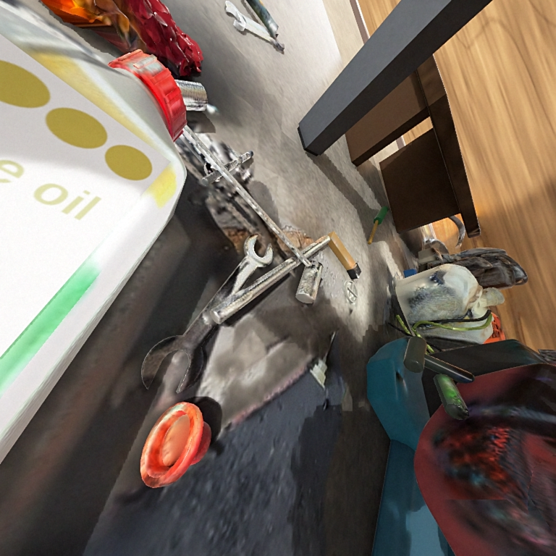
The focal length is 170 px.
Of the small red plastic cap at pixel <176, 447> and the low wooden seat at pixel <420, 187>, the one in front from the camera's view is the small red plastic cap.
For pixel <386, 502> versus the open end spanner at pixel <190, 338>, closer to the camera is the open end spanner at pixel <190, 338>.
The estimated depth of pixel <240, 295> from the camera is 0.133 m.
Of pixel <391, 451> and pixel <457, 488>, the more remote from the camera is pixel <391, 451>.
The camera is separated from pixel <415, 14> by 0.167 m.
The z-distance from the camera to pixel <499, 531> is 0.102 m.
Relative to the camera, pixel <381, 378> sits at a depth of 0.234 m.
